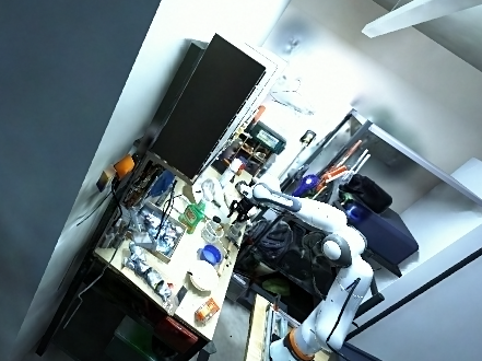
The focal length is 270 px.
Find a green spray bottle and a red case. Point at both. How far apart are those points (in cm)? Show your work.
Green spray bottle: pixel (194, 213), depth ≈ 141.7 cm
Red case: pixel (177, 335), depth ≈ 110.2 cm
Gap in the image plane ≈ 42.7 cm
Depth gap = 141.7 - 110.2 = 31.5 cm
Distance = √(gap in the image plane² + depth gap²) = √(42.7² + 31.5²) = 53.1 cm
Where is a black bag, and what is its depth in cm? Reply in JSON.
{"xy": [373, 201], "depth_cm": 181.7}
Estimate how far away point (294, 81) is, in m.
2.180
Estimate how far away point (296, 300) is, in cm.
245.9
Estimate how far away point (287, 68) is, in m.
2.162
